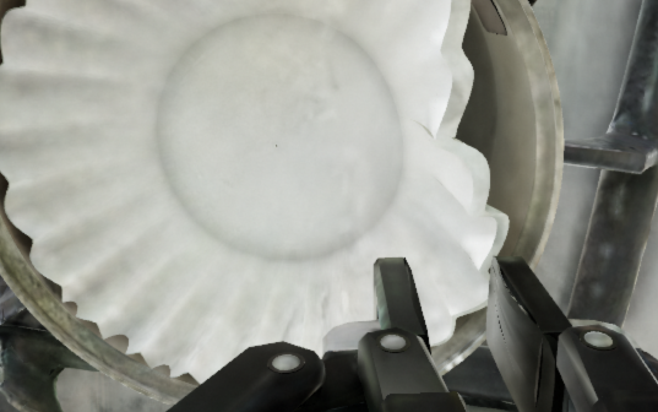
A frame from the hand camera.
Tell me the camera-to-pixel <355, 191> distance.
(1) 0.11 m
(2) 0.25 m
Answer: 2
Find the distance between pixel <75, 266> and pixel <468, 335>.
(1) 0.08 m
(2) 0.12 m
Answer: 2
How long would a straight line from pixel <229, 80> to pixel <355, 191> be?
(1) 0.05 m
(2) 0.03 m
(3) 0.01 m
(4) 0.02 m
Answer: 1
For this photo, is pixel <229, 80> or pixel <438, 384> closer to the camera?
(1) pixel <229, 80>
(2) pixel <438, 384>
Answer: 2
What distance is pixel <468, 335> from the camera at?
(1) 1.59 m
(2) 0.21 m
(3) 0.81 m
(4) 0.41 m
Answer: 2
